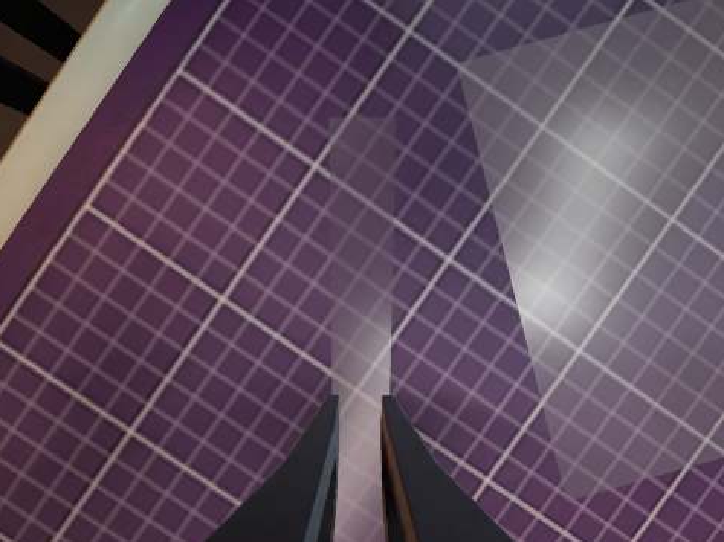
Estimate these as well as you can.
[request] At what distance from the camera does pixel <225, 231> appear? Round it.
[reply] 12 cm
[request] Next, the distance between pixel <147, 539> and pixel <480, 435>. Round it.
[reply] 11 cm
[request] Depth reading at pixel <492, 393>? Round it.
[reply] 13 cm
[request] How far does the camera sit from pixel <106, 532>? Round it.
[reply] 13 cm
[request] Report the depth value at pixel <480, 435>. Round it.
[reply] 13 cm
